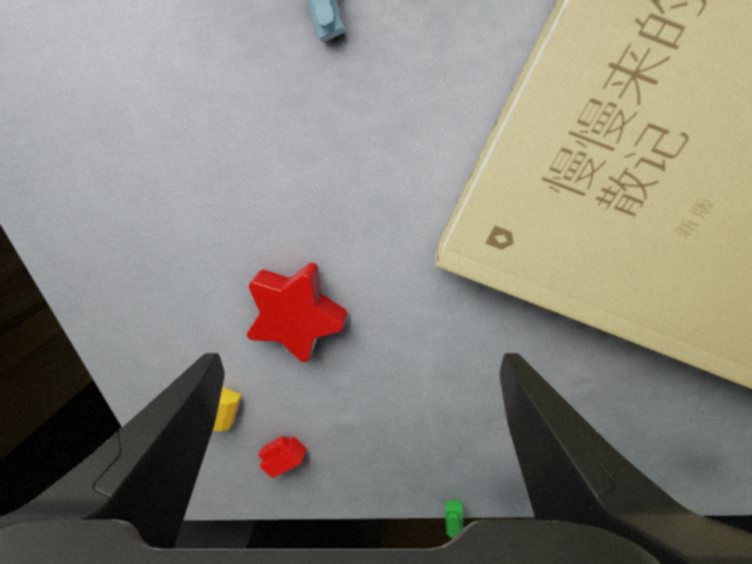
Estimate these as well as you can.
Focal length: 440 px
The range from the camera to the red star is eleven inches.
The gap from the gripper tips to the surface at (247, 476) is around eleven inches.
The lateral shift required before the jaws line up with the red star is two inches left.
